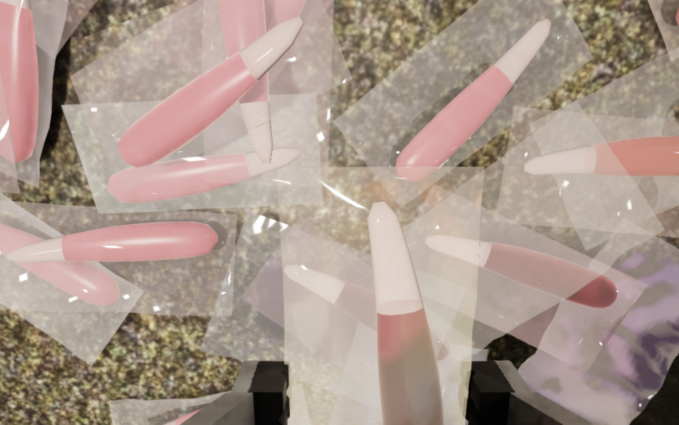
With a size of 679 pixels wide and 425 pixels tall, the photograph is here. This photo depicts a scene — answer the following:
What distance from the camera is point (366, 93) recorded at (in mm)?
202

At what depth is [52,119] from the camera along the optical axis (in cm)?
20.6

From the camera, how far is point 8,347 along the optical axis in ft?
0.77

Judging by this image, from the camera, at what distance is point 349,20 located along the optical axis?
19.5 cm

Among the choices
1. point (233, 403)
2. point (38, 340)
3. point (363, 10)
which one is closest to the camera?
point (233, 403)

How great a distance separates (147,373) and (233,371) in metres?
0.05

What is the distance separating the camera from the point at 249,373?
0.12m

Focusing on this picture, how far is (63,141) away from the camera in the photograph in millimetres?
208

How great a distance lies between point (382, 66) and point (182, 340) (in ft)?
0.62

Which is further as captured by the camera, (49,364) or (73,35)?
(49,364)

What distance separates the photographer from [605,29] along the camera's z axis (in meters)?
0.19

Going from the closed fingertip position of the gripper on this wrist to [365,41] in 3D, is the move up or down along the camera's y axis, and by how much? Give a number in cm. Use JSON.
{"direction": "up", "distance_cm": 13.8}

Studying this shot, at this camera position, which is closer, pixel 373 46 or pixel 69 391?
pixel 373 46

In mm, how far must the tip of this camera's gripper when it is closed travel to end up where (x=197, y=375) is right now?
150

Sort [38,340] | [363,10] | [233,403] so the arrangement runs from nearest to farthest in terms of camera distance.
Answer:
[233,403] → [363,10] → [38,340]

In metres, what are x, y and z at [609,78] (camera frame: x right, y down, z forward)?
(0.135, -0.067, 0.199)

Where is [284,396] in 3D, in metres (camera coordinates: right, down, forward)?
(-0.016, 0.051, 0.112)

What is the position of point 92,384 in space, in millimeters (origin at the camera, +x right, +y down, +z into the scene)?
(-148, 103, 239)

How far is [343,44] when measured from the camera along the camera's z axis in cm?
19.7

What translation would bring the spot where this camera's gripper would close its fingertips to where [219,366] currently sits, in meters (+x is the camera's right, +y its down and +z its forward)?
(-0.083, 0.038, 0.106)

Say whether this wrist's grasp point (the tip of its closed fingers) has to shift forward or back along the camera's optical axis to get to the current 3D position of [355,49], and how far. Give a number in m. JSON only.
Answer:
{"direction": "forward", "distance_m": 0.068}

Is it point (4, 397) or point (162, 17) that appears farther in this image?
point (4, 397)

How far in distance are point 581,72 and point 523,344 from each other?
150 millimetres

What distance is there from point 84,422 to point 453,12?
313mm

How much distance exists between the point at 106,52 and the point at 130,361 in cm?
17.2

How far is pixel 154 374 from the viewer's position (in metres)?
0.24
